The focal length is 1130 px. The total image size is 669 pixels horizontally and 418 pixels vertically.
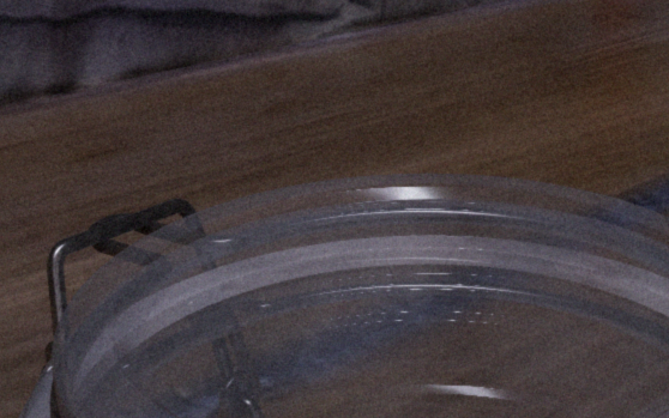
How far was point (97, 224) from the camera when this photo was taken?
0.142 m

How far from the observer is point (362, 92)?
0.495 metres

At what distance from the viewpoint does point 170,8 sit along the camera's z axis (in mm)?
537

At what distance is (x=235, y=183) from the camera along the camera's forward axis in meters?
0.395

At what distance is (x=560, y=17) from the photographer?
24.60 inches

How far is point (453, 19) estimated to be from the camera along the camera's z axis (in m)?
0.627

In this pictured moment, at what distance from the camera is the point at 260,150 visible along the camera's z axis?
427 mm

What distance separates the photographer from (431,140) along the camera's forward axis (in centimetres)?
43.1

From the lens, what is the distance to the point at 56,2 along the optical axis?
498 mm
